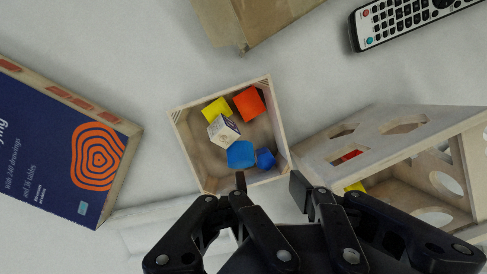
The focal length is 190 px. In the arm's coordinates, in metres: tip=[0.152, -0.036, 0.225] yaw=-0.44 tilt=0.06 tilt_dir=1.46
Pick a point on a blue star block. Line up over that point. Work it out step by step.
Blue star block: pixel (261, 160)
Going straight down, the gripper lands at: (251, 144)
Gap right in the image: about 0.013 m
Gap up in the image: about -0.017 m
Image right, in the arm's axes = (cos(yaw), sin(yaw)) = (cos(-0.44), sin(-0.44)) = (0.905, -0.426)
Image up, in the arm's axes = (-sin(yaw), cos(yaw)) = (0.426, 0.905)
Move = gap right * image right + gap up * image up = 0.013 * (0.905, -0.426) + (-0.017) * (0.426, 0.905) = (0.005, -0.021) m
Target = tip + move = (0.152, -0.036) + (0.005, -0.021) = (0.157, -0.057) m
Distance to move = sqrt(0.005^2 + (-0.021)^2) = 0.022 m
Lined up before the move (within 0.02 m)? 0.022 >= 0.02, so no
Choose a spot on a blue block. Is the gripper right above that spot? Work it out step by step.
Blue block: pixel (242, 155)
Going straight down, the gripper lands at: (251, 144)
Gap right in the image: about -0.017 m
Gap up in the image: about -0.001 m
Image right, in the arm's axes = (cos(yaw), sin(yaw)) = (cos(-0.44), sin(-0.44)) = (0.905, -0.426)
Image up, in the arm's axes = (-sin(yaw), cos(yaw)) = (0.426, 0.905)
Move = gap right * image right + gap up * image up = -0.017 * (0.905, -0.426) + (-0.001) * (0.426, 0.905) = (-0.016, 0.006) m
Target = tip + move = (0.152, -0.036) + (-0.016, 0.006) = (0.136, -0.030) m
Distance to move = sqrt((-0.016)^2 + 0.006^2) = 0.017 m
Lined up (within 0.02 m)? 0.017 < 0.02, so yes
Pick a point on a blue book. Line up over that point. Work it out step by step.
Blue book: pixel (1, 130)
Going straight down, the gripper lands at: (251, 144)
Gap right in the image: about -0.337 m
Gap up in the image: about 0.037 m
Image right, in the arm's axes = (cos(yaw), sin(yaw)) = (cos(-0.44), sin(-0.44)) = (0.905, -0.426)
Image up, in the arm's axes = (-sin(yaw), cos(yaw)) = (0.426, 0.905)
Move = gap right * image right + gap up * image up = -0.337 * (0.905, -0.426) + 0.037 * (0.426, 0.905) = (-0.289, 0.177) m
Target = tip + move = (0.152, -0.036) + (-0.289, 0.177) = (-0.137, 0.141) m
Distance to move = sqrt((-0.289)^2 + 0.177^2) = 0.339 m
Lined up before the move (within 0.02 m)? 0.339 >= 0.02, so no
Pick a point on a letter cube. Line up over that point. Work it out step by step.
Letter cube: pixel (220, 136)
Going straight down, the gripper lands at: (251, 144)
Gap right in the image: about -0.046 m
Gap up in the image: about 0.024 m
Image right, in the arm's axes = (cos(yaw), sin(yaw)) = (cos(-0.44), sin(-0.44)) = (0.905, -0.426)
Image up, in the arm's axes = (-sin(yaw), cos(yaw)) = (0.426, 0.905)
Move = gap right * image right + gap up * image up = -0.046 * (0.905, -0.426) + 0.024 * (0.426, 0.905) = (-0.031, 0.041) m
Target = tip + move = (0.152, -0.036) + (-0.031, 0.041) = (0.121, 0.005) m
Distance to move = sqrt((-0.031)^2 + 0.041^2) = 0.051 m
Lined up before the move (within 0.02 m)? 0.051 >= 0.02, so no
